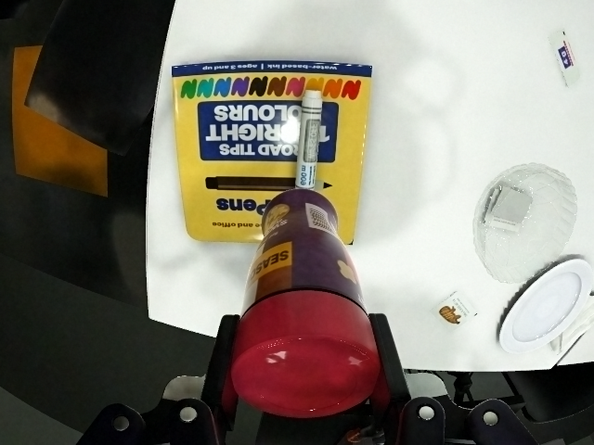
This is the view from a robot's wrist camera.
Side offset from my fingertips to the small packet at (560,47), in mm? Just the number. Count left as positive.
-265
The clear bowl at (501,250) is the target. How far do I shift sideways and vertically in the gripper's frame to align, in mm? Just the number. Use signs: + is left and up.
[-224, -70]
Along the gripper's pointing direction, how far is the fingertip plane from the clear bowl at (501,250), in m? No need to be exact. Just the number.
0.16
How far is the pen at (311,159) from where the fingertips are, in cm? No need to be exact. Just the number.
15
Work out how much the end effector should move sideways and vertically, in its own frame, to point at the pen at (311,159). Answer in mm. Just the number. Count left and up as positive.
[-8, 26]
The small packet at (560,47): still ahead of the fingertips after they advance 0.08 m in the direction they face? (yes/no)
Yes
